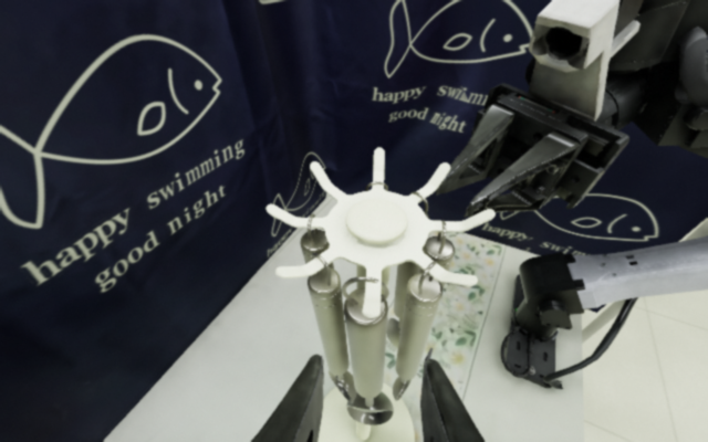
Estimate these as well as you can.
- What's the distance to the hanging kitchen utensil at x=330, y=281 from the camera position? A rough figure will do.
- 13 centimetres.
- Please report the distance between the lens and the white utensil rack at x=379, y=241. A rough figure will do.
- 12 centimetres.
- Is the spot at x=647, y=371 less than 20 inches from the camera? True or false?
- False.
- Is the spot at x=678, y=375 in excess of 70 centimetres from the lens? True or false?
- True.
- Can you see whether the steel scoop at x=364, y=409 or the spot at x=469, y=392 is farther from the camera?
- The spot at x=469, y=392.
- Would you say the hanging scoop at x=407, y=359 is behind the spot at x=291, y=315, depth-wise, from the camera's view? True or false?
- False.
